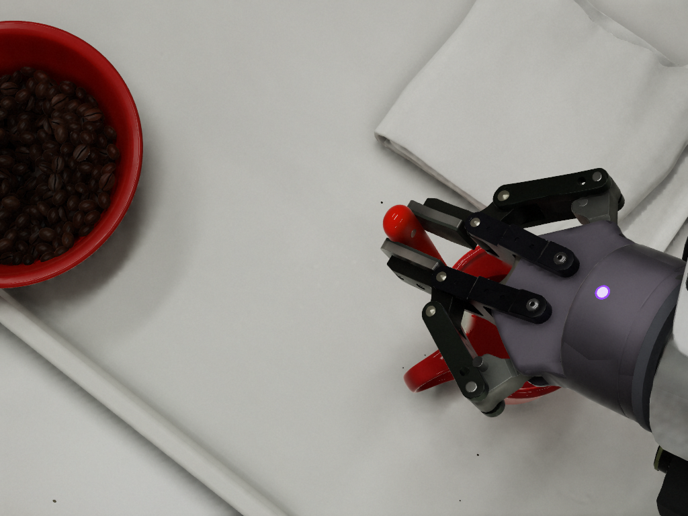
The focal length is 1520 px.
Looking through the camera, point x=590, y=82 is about 0.924 metres away.
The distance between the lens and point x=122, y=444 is 0.923 metres.
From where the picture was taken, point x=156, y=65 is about 0.968 metres away.
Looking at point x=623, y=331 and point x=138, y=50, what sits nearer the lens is point x=623, y=331.
